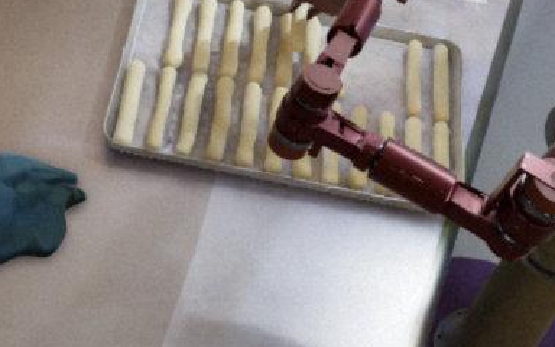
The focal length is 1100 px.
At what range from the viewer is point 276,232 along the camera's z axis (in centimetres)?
190.8

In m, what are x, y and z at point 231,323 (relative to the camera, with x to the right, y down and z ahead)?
(-0.073, 0.240, 1.771)

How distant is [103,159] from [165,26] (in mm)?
360

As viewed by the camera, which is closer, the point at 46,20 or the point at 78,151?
the point at 78,151

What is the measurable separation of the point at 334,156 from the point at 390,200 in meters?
0.135

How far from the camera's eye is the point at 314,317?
1807 mm

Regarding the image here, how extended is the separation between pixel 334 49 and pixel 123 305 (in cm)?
52.1

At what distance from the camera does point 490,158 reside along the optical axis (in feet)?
10.993

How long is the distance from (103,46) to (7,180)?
399 millimetres

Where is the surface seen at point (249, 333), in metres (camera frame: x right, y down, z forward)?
(-0.045, 0.256, 1.765)

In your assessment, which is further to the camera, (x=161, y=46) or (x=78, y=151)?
(x=161, y=46)

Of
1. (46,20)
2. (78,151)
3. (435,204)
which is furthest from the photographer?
(46,20)

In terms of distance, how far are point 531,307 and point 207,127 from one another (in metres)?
0.754

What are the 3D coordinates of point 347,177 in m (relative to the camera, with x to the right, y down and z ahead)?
(0.129, 0.007, 2.014)

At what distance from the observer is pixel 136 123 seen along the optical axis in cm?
199.7

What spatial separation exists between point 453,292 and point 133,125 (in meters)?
0.981

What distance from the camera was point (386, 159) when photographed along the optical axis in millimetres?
1653

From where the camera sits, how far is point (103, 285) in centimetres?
177.4

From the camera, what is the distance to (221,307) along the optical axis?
178.8cm

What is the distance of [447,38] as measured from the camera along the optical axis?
7.650ft

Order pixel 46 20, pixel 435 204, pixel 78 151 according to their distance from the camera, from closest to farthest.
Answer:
pixel 435 204 → pixel 78 151 → pixel 46 20

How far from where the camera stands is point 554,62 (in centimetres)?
370.7
